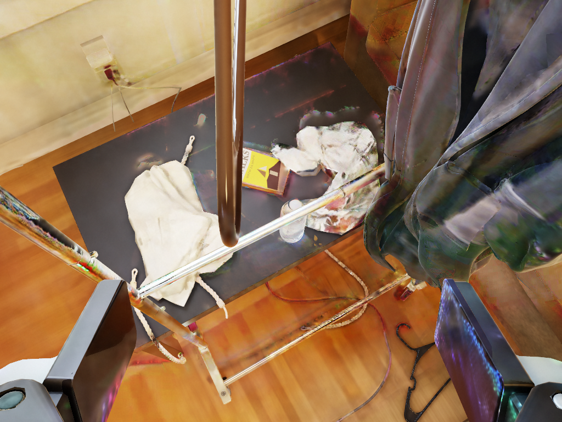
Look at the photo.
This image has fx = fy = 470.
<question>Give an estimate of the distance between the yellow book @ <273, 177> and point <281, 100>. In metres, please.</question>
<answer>The estimated distance from point <281, 100> to the yellow book @ <273, 177> is 0.260 metres.</answer>
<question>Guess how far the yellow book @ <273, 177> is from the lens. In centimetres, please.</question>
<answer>The yellow book @ <273, 177> sits 125.5 centimetres from the camera.</answer>
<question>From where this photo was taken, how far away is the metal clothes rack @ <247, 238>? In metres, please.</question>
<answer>The metal clothes rack @ <247, 238> appears at a camera distance of 0.772 metres.</answer>
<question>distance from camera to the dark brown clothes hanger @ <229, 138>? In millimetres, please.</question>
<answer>From where the picture was taken, the dark brown clothes hanger @ <229, 138> is about 168 millimetres away.</answer>
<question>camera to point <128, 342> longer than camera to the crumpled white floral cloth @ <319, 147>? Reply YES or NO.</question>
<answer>NO</answer>
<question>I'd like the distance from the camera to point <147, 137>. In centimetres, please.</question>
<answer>Along the camera's viewing axis, point <147, 137> is 132.1 centimetres out.</answer>
